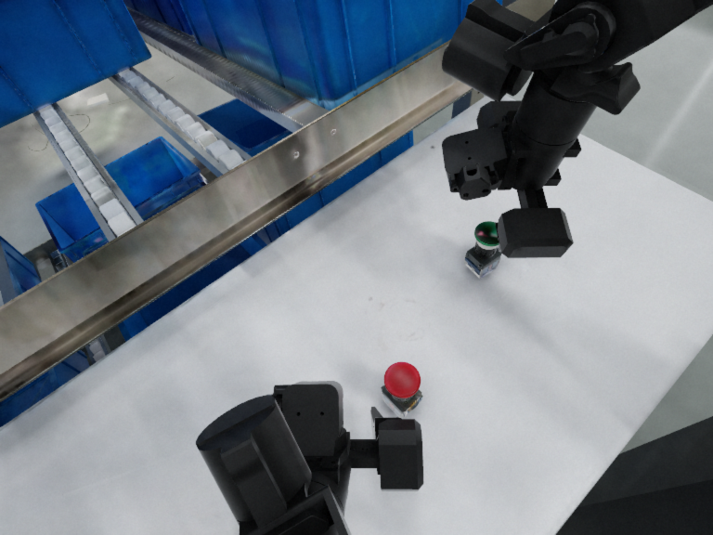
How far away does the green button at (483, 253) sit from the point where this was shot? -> approximately 56.0 centimetres
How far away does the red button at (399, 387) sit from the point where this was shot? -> approximately 43.9 centimetres
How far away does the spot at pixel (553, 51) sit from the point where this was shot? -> approximately 28.6 centimetres
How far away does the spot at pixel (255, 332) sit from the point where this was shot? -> approximately 58.1 centimetres
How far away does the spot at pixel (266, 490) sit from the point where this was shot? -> approximately 25.4 centimetres
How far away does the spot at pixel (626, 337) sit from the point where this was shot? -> approximately 53.6 centimetres
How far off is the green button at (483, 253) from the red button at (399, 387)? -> approximately 22.5 centimetres
